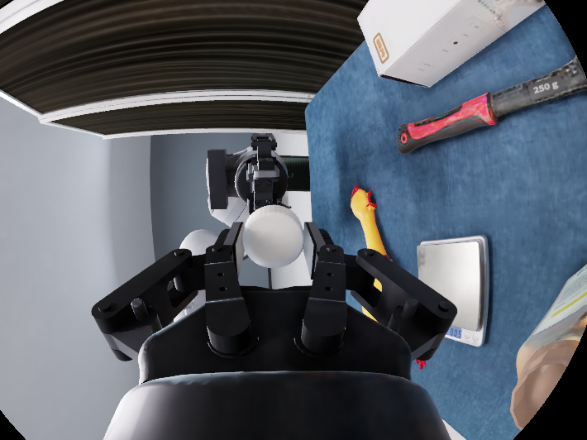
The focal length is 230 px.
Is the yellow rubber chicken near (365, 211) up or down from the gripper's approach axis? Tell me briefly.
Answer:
The gripper should go down.
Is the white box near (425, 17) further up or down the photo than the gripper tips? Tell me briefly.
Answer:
In the photo, the white box near (425, 17) appears further up.
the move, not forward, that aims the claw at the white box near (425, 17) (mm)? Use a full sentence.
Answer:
The move is 133 millimetres to the right and 185 millimetres up.
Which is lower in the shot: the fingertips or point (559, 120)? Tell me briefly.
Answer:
The fingertips are lower in the shot.
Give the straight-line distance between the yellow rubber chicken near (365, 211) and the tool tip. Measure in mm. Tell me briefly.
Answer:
Distance is 280 millimetres.
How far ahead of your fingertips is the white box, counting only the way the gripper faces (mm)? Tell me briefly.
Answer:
About 30 millimetres along the axis.
